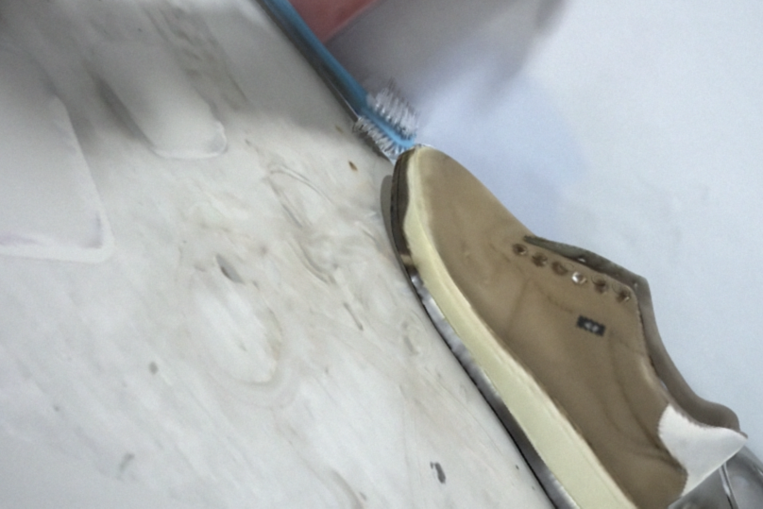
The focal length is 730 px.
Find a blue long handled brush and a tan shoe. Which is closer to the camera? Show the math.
Blue long handled brush: pixel (393, 128), depth ≈ 55.1 cm
Tan shoe: pixel (503, 300), depth ≈ 44.6 cm
Comparison: 44.6 < 55.1
Closer to the camera: tan shoe
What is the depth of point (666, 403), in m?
0.426
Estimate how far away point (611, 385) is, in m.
0.434
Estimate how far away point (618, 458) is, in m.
0.437
